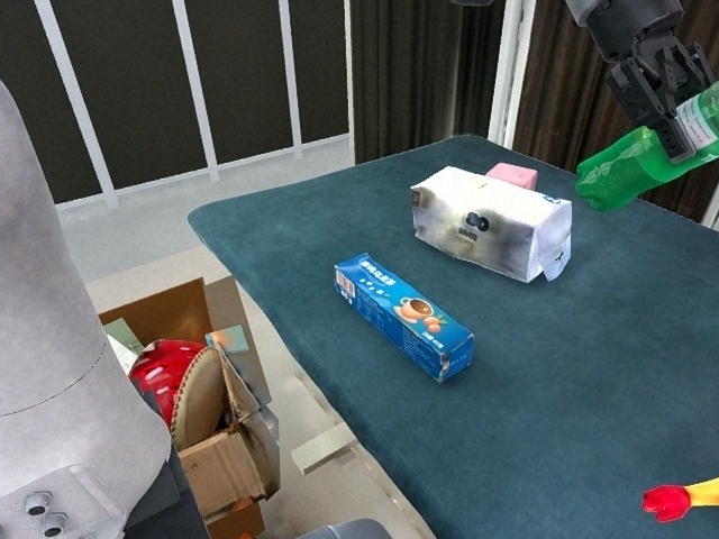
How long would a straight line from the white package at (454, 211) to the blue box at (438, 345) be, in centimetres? 25.0 cm.
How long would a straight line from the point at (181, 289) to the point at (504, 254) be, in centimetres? 91.5 cm.
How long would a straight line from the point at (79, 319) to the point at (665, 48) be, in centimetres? 54.4 cm.
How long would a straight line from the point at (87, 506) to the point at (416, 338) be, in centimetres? 33.2 cm.
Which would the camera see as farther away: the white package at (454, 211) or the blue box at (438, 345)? The white package.
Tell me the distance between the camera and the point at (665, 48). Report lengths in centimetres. 43.5 cm.
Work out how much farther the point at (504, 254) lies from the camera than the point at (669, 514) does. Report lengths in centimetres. 39.1 cm.
